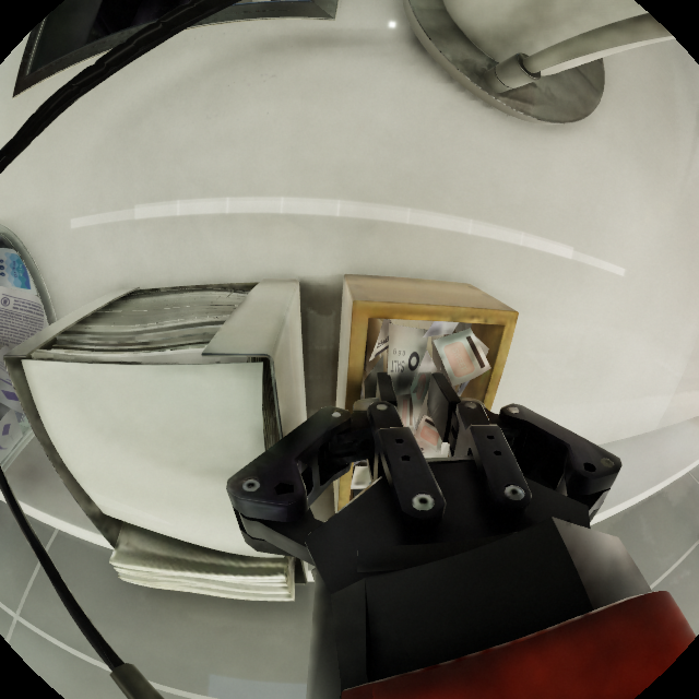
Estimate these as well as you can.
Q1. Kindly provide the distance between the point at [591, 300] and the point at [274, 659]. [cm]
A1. 36.9 cm

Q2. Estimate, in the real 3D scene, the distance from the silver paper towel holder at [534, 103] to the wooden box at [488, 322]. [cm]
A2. 15.7 cm

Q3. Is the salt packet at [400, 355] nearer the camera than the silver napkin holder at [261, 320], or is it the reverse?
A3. the silver napkin holder

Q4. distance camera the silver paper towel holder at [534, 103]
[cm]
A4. 13.2 cm

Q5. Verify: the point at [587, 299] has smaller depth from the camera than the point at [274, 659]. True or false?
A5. false

